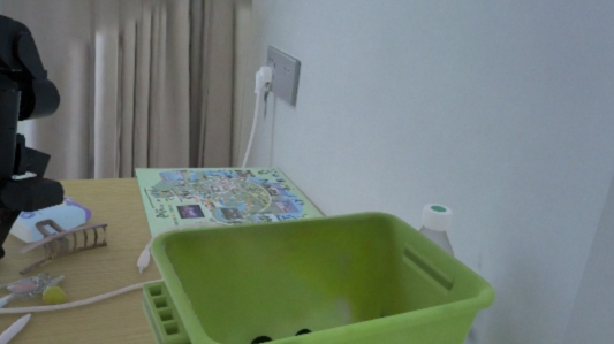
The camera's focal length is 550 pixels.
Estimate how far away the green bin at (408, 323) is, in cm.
44.3
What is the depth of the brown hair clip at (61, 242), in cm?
77.3
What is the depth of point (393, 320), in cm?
41.2
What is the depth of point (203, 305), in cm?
52.6
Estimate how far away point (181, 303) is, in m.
0.40
